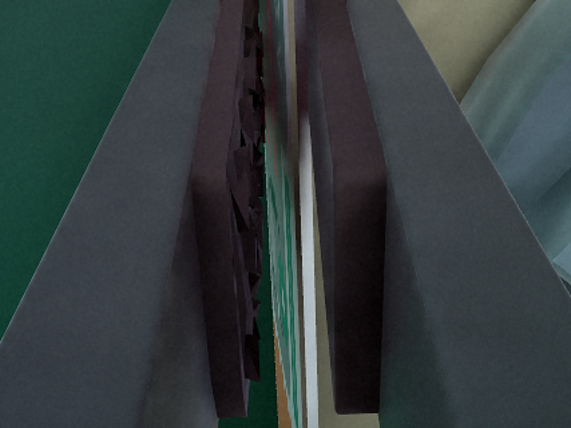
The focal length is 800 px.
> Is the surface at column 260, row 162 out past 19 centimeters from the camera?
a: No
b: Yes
a
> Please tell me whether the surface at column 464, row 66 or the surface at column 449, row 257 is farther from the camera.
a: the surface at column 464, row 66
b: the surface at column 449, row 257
a
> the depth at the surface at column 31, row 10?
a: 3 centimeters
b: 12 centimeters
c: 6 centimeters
b
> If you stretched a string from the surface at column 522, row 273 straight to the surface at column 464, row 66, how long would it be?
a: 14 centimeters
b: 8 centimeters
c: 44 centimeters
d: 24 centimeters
b
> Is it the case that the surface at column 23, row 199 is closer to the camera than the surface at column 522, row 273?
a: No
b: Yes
a
